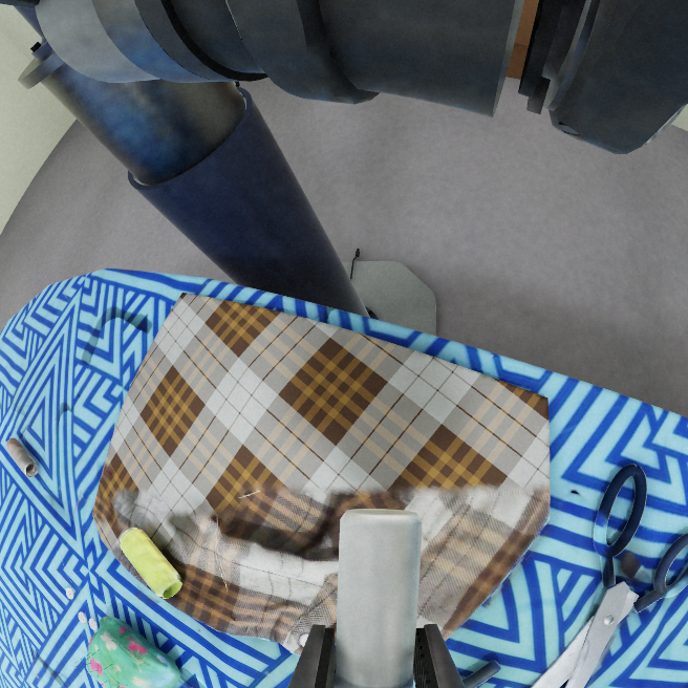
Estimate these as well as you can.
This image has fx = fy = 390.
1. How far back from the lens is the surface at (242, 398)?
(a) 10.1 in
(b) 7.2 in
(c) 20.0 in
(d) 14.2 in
a
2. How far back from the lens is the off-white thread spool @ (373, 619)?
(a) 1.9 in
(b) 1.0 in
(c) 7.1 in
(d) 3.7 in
d
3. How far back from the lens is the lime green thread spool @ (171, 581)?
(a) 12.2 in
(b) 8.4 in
b
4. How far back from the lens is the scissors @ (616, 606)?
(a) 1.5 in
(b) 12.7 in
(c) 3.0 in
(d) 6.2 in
d
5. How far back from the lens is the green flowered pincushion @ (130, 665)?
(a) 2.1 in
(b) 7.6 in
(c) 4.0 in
b
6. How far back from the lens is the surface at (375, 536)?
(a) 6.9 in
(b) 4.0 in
b
